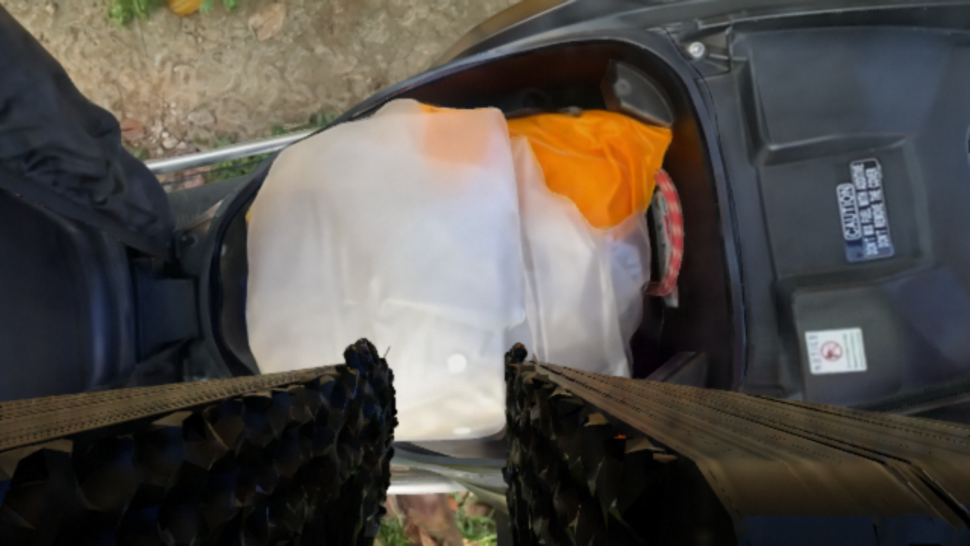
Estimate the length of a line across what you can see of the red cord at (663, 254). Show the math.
True size ≈ 10.6 cm
Edge pixels: (663, 169), (663, 301)
Size in the image = 301 - 169 = 132 px
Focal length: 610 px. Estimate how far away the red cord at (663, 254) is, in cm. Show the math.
Depth = focal length · true size / size in the image = 610 · 10.6 / 132 = 49.0 cm
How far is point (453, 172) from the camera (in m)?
0.42
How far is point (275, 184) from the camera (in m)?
0.45
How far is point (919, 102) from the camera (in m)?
0.39
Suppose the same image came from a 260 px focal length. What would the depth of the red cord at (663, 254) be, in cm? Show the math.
Depth = focal length · true size / size in the image = 260 · 10.6 / 132 = 20.9 cm
